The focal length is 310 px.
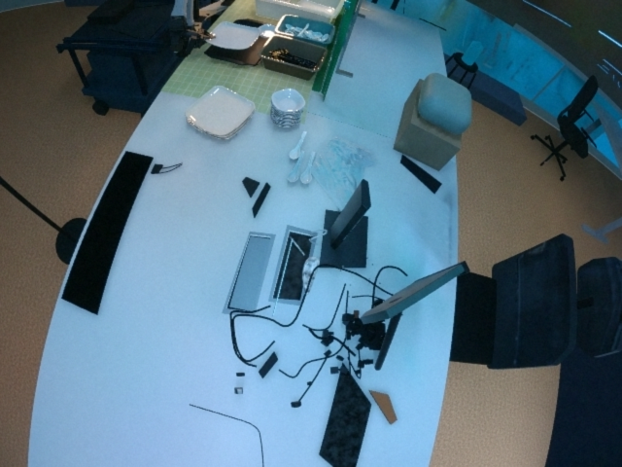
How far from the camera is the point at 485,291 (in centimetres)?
144.7

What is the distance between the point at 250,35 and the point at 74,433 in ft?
6.09

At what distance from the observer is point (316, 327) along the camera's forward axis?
3.195 feet

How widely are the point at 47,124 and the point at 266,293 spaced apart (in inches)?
98.27

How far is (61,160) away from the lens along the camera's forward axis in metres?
1.75

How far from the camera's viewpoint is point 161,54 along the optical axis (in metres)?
1.78

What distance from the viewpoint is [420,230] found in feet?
3.87

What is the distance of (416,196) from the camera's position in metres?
1.24

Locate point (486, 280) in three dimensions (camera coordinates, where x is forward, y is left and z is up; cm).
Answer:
(147.1, -94.4, -25.4)

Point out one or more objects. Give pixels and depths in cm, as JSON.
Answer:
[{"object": "long black slab", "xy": [124, 176], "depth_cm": 101.6}, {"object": "black flat panel", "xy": [345, 427], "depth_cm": 85.4}, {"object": "grey-brown bin", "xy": [279, 40], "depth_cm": 136.0}, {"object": "rounded blue-grey block", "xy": [441, 95], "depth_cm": 104.9}, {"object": "plate", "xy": [245, 39], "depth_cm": 130.0}, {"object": "clear plastic bag", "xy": [336, 180], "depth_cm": 118.0}]

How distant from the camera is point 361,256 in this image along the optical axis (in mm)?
1078

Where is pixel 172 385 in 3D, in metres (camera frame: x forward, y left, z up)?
(0.819, 0.432, -0.474)

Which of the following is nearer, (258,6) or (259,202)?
(259,202)

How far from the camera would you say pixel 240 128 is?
46.00 inches

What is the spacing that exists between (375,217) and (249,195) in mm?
479

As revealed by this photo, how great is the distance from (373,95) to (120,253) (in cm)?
132.2

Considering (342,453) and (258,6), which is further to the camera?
(258,6)
